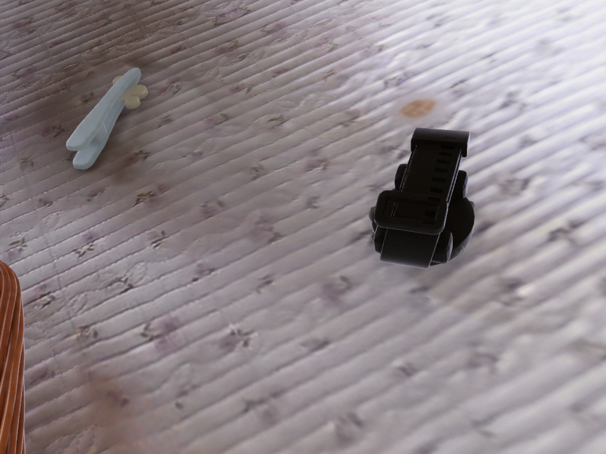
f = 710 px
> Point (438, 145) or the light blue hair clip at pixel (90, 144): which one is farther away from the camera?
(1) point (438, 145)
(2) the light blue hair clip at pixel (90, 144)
(2) the light blue hair clip at pixel (90, 144)
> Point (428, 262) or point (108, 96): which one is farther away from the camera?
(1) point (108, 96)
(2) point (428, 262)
(1) point (108, 96)
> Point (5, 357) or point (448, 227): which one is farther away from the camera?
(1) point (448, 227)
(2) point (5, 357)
(1) point (448, 227)
